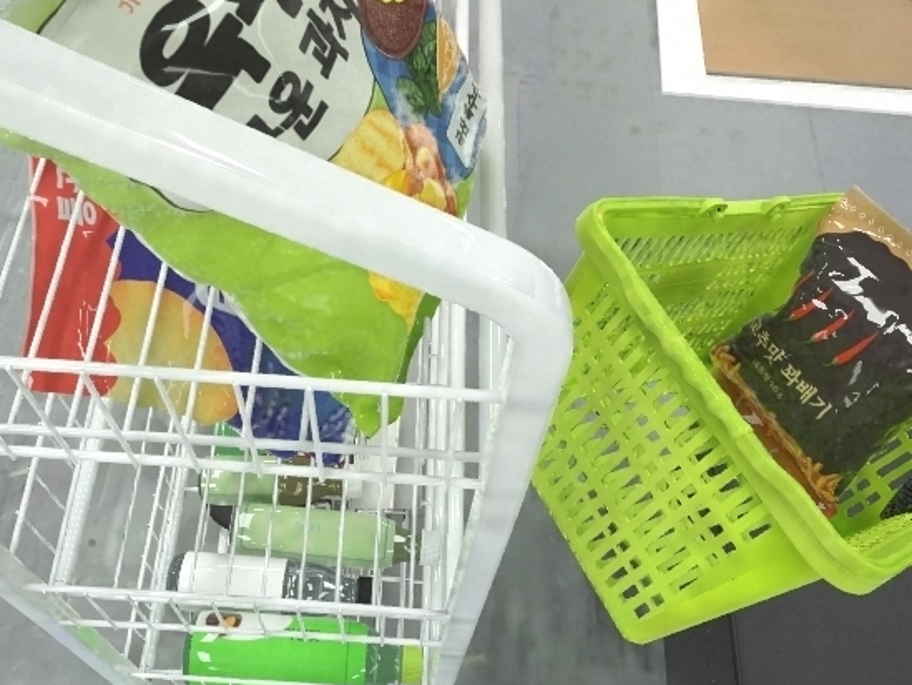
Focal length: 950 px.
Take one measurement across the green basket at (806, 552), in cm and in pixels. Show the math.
True size ≈ 25.1 cm
Edge pixels: (663, 196), (755, 603)
Apparent size = √((755 - 663)² + (603 - 196)²) = 417 px
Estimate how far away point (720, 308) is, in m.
0.80
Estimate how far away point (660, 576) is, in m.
0.57
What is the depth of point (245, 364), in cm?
48.0
